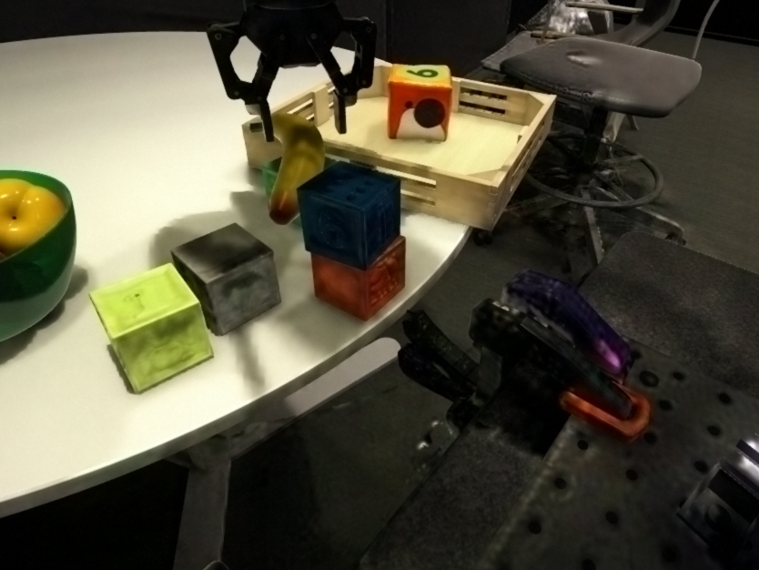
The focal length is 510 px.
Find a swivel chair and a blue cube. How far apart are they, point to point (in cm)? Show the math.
Swivel chair: at (663, 89), depth: about 132.7 cm
Blue cube: at (340, 199), depth: about 35.5 cm
Offset in the image plane: about 75.6 cm
Depth offset = 132.7 - 35.5 = 97.2 cm
Total distance = sqrt(offset in the image plane^2 + depth offset^2) = sqrt(75.6^2 + 97.2^2) = 123.1 cm
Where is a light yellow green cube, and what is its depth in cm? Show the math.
Location: (169, 310)
Edges: (132, 276), (179, 371)
Span in pixels = sqrt((179 - 132)^2 + (371 - 276)^2) = 106 px
Actual span: about 7.3 cm
Depth = focal length * actual span / span in pixels = 510 * 7.3 / 106 = 35.1 cm
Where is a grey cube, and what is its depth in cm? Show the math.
Location: (247, 274)
Edges: (209, 233), (256, 316)
Span in pixels = sqrt((256 - 209)^2 + (316 - 233)^2) = 95 px
Actual span: about 7.5 cm
Depth = focal length * actual span / span in pixels = 510 * 7.5 / 95 = 40.3 cm
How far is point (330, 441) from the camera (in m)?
1.13
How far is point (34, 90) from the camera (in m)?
0.76
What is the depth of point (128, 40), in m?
0.98
